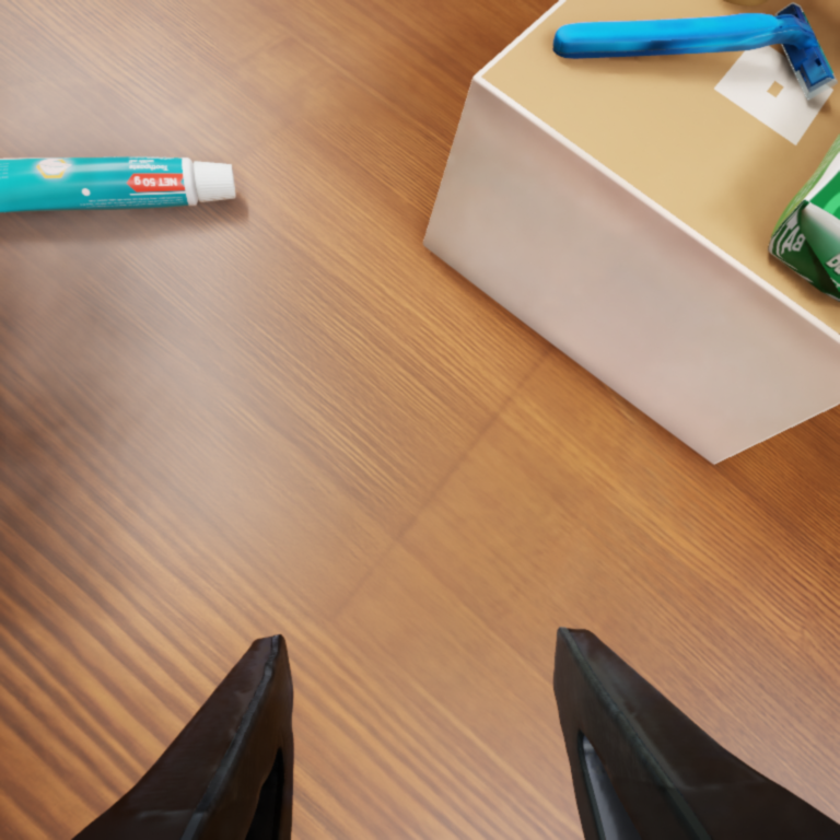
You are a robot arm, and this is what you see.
### Measure the sideways offset of the teal toothpaste tube at pixel 71,187 from the jaws. Answer in a sentence.
In the left-right direction, the teal toothpaste tube at pixel 71,187 is displaced from the claw by 15 cm to the left.

### Before approaching the spot at pixel 280,70, how far must I move horizontally and vertically to be lined up? Answer in a sentence.
For a straight-on approach to the spot at pixel 280,70, shift the end effector 7 cm to the left and 11 cm up.

### What's the remaining forward stroke to the teal toothpaste tube at pixel 71,187? Answer in a sentence.
The fingertips would draw even with the teal toothpaste tube at pixel 71,187 after a forward move of 23 cm.

